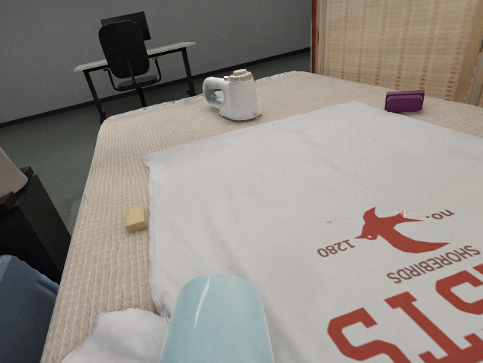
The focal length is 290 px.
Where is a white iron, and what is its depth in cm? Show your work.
Pixel: (238, 90)
Endpoints: (228, 76), (234, 122)
Size in the image = √((234 − 228)² + (122 − 76)²) = 46 px
Real size ≈ 11.3 cm
Distance from the camera = focal length × real size / size in the image = 290 × 11.3 / 46 = 71.2 cm
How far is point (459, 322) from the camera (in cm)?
21.0
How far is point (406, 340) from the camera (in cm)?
20.6
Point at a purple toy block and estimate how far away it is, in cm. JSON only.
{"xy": [410, 98], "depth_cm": 53.9}
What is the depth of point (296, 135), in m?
0.551
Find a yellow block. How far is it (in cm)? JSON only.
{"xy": [136, 213], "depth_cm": 39.7}
